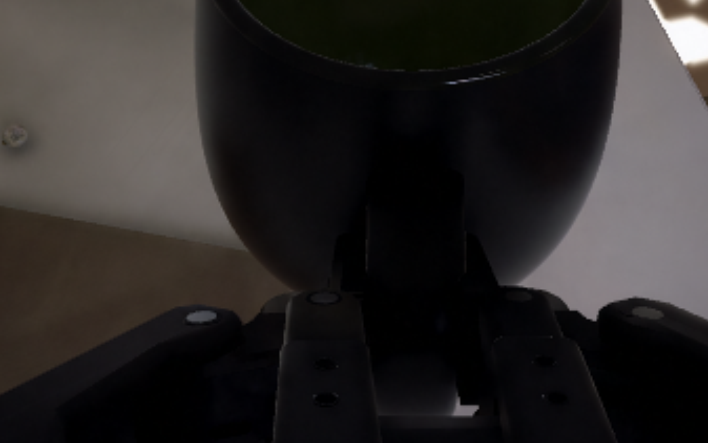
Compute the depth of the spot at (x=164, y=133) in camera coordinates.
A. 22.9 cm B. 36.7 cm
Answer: B
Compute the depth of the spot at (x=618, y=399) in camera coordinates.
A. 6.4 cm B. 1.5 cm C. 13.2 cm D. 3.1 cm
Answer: C
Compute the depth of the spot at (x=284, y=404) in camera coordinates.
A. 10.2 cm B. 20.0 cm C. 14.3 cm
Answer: A
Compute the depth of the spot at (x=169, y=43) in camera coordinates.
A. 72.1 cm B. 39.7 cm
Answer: B
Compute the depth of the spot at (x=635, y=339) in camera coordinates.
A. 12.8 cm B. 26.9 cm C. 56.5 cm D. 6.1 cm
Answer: A
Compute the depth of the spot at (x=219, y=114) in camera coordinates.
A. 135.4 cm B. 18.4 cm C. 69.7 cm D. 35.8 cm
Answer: B
